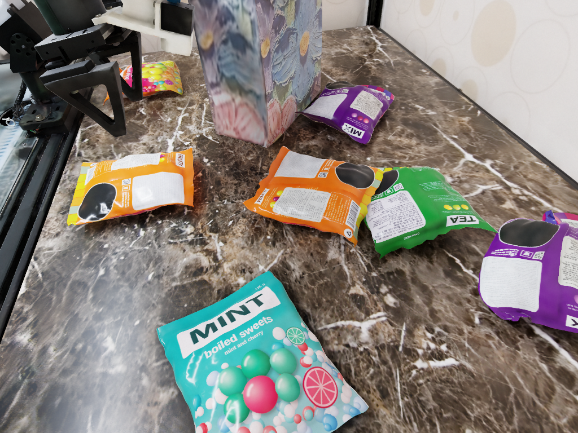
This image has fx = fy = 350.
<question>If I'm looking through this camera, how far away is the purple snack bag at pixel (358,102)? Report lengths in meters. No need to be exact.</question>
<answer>0.58 m</answer>
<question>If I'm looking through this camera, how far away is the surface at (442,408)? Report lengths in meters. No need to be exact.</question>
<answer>0.29 m</answer>
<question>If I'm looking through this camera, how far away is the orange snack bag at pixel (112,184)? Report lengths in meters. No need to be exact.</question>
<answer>0.45 m</answer>
